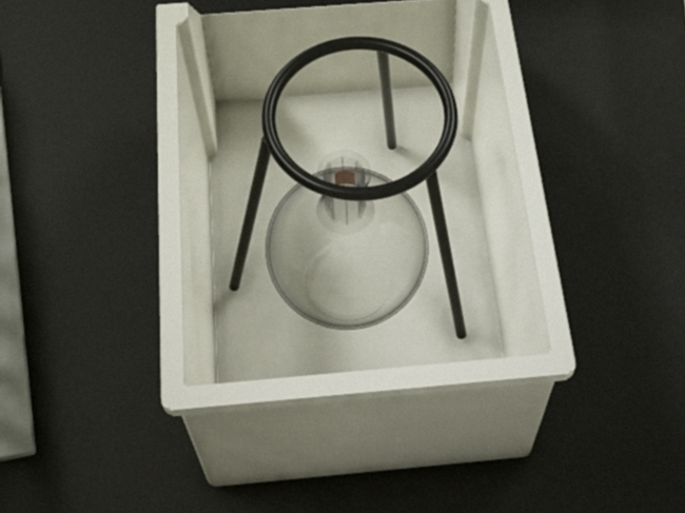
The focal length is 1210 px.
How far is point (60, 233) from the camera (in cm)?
61.7
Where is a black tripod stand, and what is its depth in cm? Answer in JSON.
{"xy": [356, 193], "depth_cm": 48.4}
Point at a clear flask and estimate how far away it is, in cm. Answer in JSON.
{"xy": [310, 268], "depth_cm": 53.8}
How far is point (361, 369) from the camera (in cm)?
58.2
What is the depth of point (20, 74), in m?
0.663
